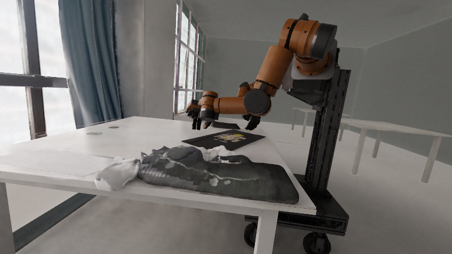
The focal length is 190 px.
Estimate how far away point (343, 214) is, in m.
1.094
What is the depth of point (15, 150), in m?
0.754
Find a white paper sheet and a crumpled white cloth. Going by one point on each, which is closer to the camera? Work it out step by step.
White paper sheet: at (87, 167), depth ≈ 65.9 cm
Crumpled white cloth: at (122, 174), depth ≈ 55.1 cm
Depths: 55.1 < 65.9
Closer: crumpled white cloth
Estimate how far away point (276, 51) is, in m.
0.729
